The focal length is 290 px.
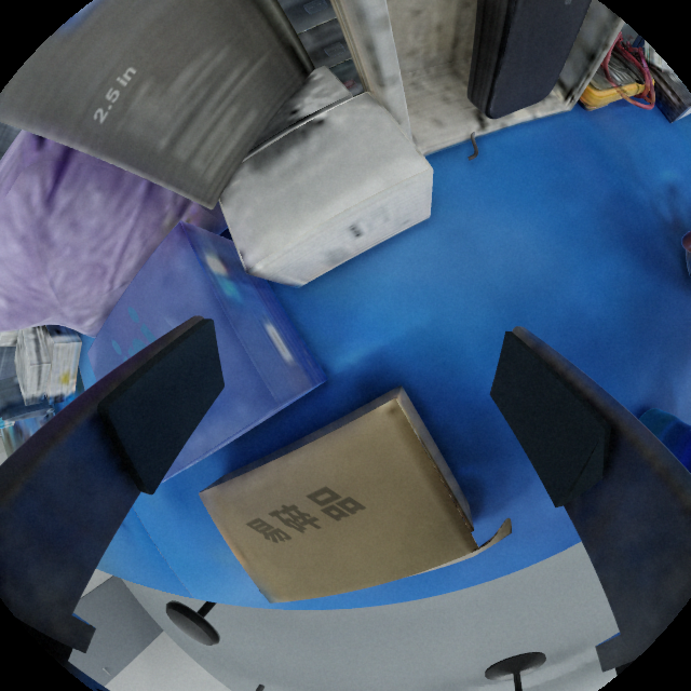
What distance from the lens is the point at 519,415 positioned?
0.06m

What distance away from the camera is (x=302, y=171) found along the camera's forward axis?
0.577ft

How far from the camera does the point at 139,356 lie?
50 mm

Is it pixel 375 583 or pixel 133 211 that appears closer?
pixel 133 211

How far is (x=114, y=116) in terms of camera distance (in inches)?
3.31

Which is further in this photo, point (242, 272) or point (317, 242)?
point (242, 272)

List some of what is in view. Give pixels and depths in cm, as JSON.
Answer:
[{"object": "booklets", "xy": [29, 341], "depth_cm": 30.9}, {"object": "brown cardboard box", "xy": [368, 499], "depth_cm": 21.5}, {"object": "small white box", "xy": [278, 221], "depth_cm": 18.2}]

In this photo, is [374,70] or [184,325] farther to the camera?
[374,70]

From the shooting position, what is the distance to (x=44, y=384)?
348 millimetres

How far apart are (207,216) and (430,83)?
0.27 m

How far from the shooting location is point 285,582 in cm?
23.4

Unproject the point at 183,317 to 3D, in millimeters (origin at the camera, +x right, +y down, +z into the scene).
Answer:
(-119, -20, 194)

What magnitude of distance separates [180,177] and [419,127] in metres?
0.21

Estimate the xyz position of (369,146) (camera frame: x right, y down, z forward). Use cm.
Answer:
(1.6, -13.1, 16.4)

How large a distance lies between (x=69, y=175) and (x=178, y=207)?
106 mm

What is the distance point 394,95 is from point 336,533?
0.34 meters

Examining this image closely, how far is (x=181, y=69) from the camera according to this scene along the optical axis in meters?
0.09

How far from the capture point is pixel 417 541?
20.4 cm
